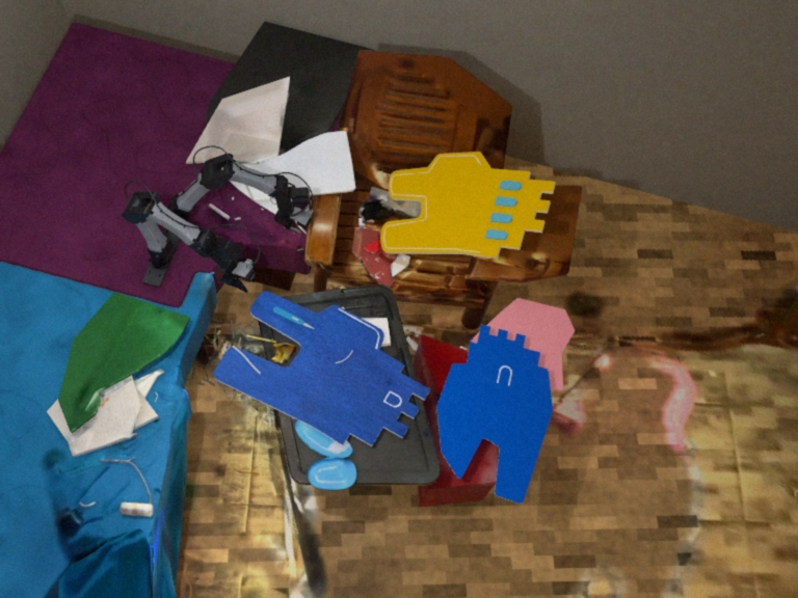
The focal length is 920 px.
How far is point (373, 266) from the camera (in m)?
3.759
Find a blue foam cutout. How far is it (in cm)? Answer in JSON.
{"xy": [486, 403], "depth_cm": 344.7}
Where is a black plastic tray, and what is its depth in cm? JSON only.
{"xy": [400, 455], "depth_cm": 329.5}
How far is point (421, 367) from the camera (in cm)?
359.1
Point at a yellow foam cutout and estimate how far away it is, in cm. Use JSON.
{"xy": [469, 214], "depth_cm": 361.7}
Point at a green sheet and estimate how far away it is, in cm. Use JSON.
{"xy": [115, 332], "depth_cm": 326.4}
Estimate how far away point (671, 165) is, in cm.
424.0
